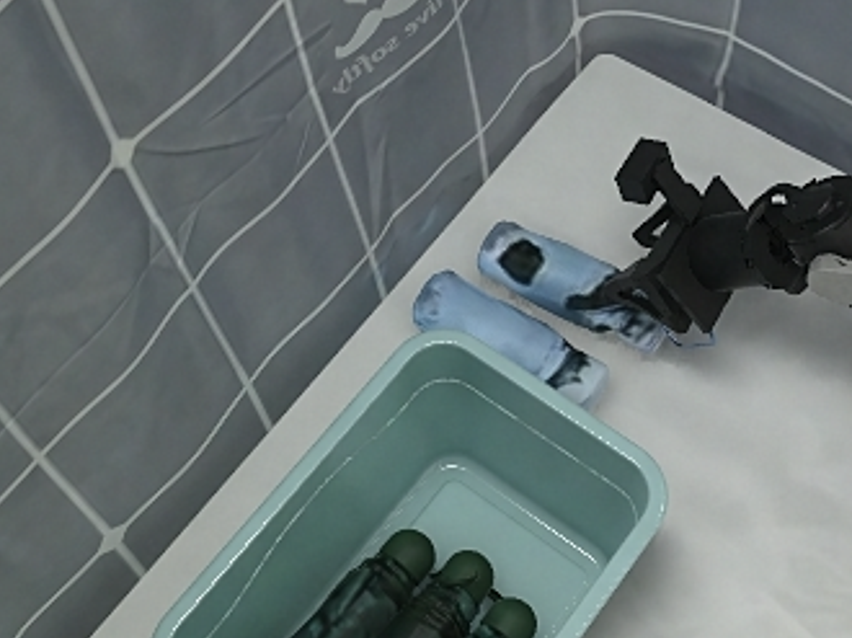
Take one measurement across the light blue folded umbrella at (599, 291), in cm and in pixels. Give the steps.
Physical size ≈ 5.8 cm
Opposite edges: (581, 327), (612, 266)
Apparent size = √((612 - 581)² + (327 - 266)²) = 68 px
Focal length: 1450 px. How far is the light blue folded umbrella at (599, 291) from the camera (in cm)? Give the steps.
Distance = focal length × physical size / apparent size = 1450 × 5.8 / 68 = 123.7 cm
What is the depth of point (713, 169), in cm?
131.9
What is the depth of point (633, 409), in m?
1.20
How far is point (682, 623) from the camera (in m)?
1.10
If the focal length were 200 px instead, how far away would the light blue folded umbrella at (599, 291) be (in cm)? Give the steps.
Distance = focal length × physical size / apparent size = 200 × 5.8 / 68 = 17.1 cm
